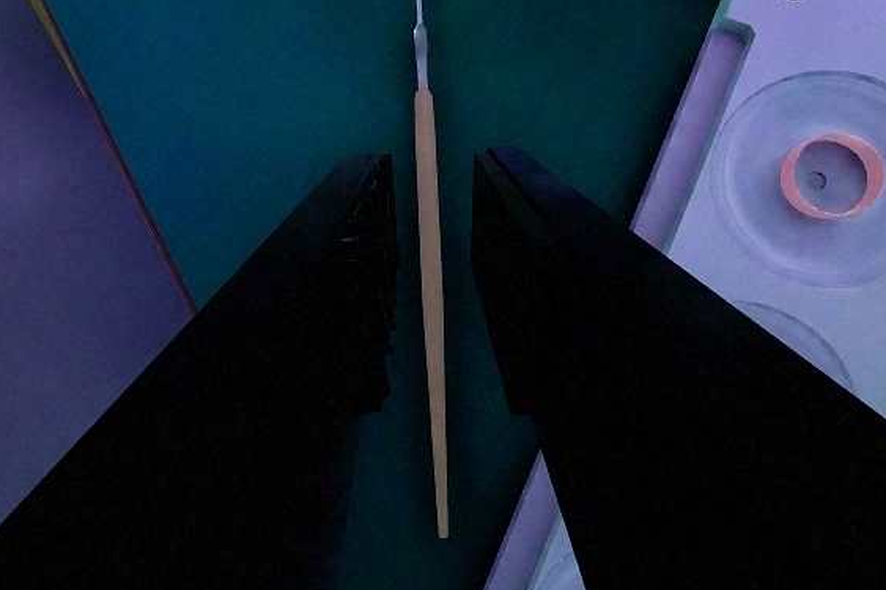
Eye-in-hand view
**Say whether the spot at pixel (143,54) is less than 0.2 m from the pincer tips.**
yes

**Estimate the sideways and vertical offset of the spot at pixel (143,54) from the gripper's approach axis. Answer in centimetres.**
Move 9.7 cm left and 3.3 cm up.

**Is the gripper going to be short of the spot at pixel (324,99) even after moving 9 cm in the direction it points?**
no

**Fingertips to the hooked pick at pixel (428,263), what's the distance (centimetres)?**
It measures 2.0 cm.

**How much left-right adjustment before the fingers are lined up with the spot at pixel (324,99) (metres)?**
Should be 0.033 m left.

